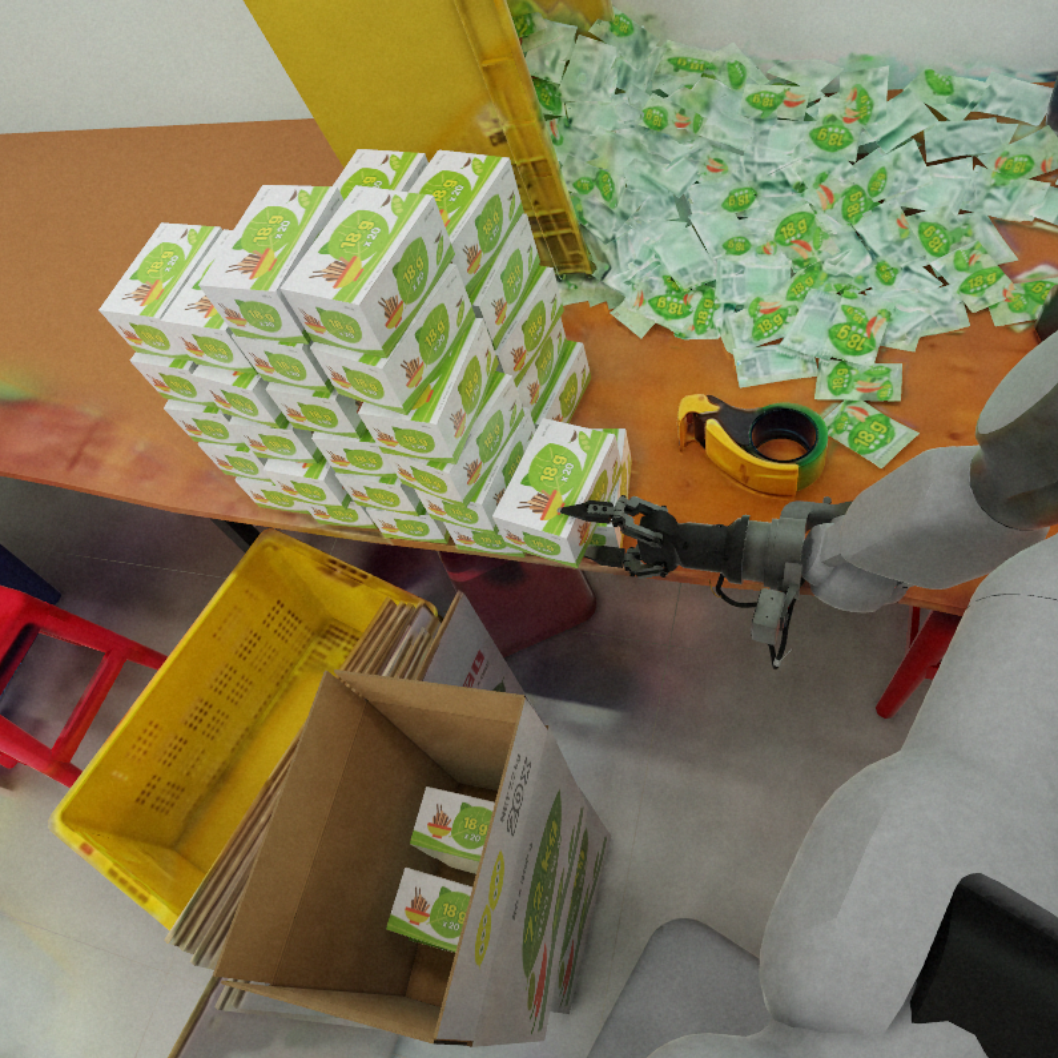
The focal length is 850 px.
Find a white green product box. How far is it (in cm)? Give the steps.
Pixel: (378, 375)
Opposite edges: (337, 392), (473, 313)
Size in pixels = sqrt((473 - 337)^2 + (392 - 313)^2) = 157 px
True size: about 16.4 cm
Distance from the camera = focal length * true size / size in pixels = 850 * 16.4 / 157 = 88.8 cm
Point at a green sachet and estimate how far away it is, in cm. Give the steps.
Pixel: (843, 423)
Opposite edges: (834, 409), (900, 451)
Size in pixels = sqrt((900 - 834)^2 + (451 - 409)^2) = 78 px
True size: about 9.4 cm
Distance from the camera = focal length * true size / size in pixels = 850 * 9.4 / 78 = 102.4 cm
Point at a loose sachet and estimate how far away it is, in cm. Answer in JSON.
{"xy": [836, 383], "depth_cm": 107.7}
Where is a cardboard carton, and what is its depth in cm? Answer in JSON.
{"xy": [336, 815], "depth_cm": 92.4}
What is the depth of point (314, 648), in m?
1.72
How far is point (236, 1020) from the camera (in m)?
1.06
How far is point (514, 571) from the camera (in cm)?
153.7
